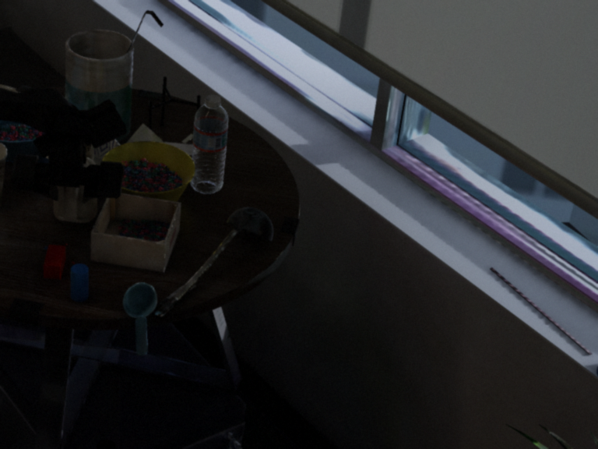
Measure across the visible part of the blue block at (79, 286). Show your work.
True size: about 6.6 cm
Endpoints: (79, 263), (79, 301)
Size in pixels = 301 - 263 = 38 px
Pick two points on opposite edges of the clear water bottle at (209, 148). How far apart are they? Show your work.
True size: about 6.4 cm
Endpoints: (192, 147), (226, 149)
Size in pixels = sqrt((226 - 192)^2 + (149 - 147)^2) = 34 px
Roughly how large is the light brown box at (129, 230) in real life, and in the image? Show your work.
True size: about 15.3 cm
Endpoints: (94, 224), (176, 238)
Size in pixels = sqrt((176 - 94)^2 + (238 - 224)^2) = 83 px
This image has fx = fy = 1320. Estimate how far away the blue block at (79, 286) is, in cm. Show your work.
Distance = focal length * true size / size in pixels = 1320 * 6.6 / 38 = 229.3 cm
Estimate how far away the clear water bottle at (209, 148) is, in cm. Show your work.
Distance = focal length * true size / size in pixels = 1320 * 6.4 / 34 = 248.5 cm
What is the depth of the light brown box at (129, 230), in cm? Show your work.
Distance = focal length * true size / size in pixels = 1320 * 15.3 / 83 = 243.3 cm
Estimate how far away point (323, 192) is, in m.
3.005
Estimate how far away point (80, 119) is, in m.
2.131
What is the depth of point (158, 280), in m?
2.293
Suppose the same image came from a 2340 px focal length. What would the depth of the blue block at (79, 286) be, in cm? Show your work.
Distance = focal length * true size / size in pixels = 2340 * 6.6 / 38 = 406.4 cm
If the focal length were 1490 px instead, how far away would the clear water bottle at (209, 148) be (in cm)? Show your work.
Distance = focal length * true size / size in pixels = 1490 * 6.4 / 34 = 280.5 cm
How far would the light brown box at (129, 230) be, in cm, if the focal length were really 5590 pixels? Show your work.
Distance = focal length * true size / size in pixels = 5590 * 15.3 / 83 = 1030.4 cm
